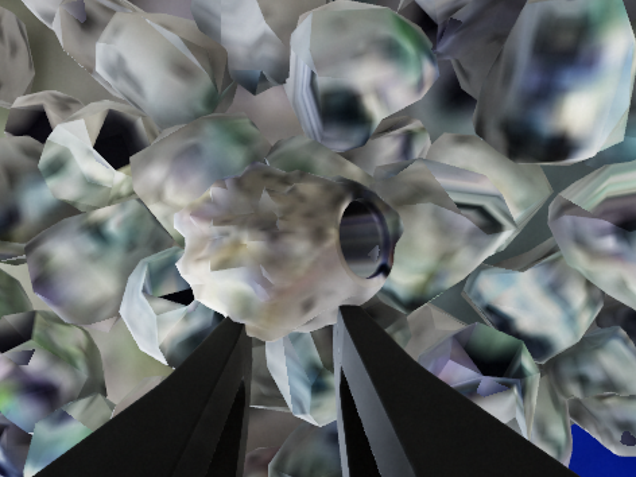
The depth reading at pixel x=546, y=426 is 0.136 meters.
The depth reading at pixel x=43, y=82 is 0.198 meters.
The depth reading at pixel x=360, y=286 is 0.077 meters.
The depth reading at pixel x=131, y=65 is 0.119 meters.
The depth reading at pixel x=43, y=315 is 0.135 meters.
